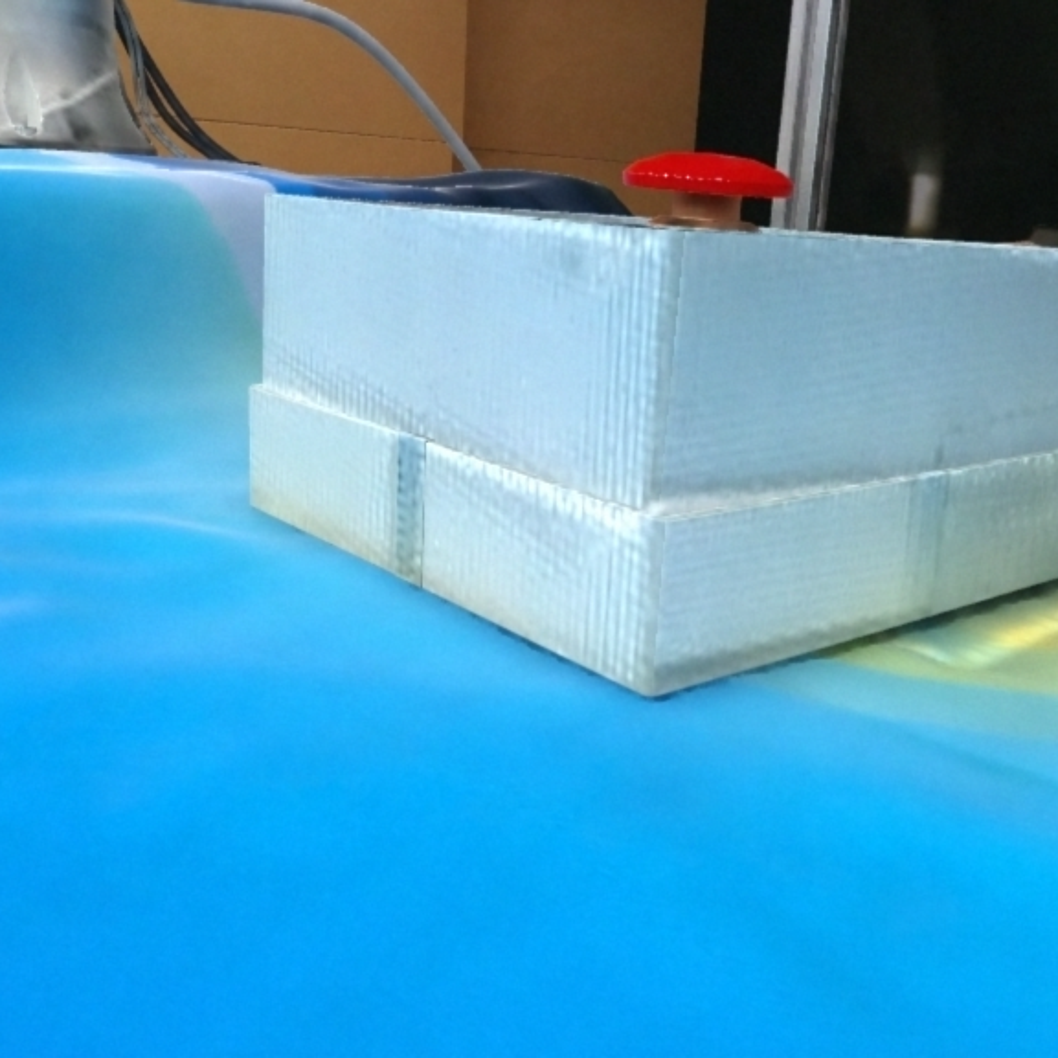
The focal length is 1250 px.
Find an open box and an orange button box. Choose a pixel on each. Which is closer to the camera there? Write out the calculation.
Open box: pixel (430, 344), depth ≈ 25.0 cm
Orange button box: pixel (709, 190), depth ≈ 27.9 cm
Depths: 25.0 < 27.9
Closer: open box
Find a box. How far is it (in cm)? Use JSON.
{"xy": [542, 575], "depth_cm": 22.7}
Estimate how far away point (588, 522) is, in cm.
21.5
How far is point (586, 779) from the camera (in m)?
0.178
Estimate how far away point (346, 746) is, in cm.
18.4
